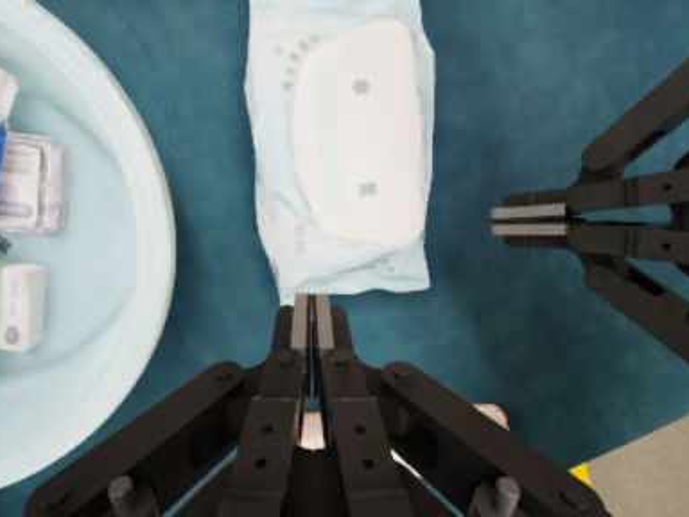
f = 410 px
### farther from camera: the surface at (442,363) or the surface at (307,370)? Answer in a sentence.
Between the surface at (442,363) and the surface at (307,370), the object deeper in the scene is the surface at (442,363).

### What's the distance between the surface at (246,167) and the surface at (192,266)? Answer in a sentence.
The distance separating the surface at (246,167) and the surface at (192,266) is roughly 7.9 cm.

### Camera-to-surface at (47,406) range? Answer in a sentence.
The distance from the camera to the surface at (47,406) is 21.2 cm.

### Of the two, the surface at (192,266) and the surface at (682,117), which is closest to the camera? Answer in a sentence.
For the surface at (192,266) versus the surface at (682,117), closer to the camera is the surface at (682,117).

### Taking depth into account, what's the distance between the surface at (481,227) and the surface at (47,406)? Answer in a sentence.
The straight-line distance between the surface at (481,227) and the surface at (47,406) is 30.5 cm.

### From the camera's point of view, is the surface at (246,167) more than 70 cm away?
nope

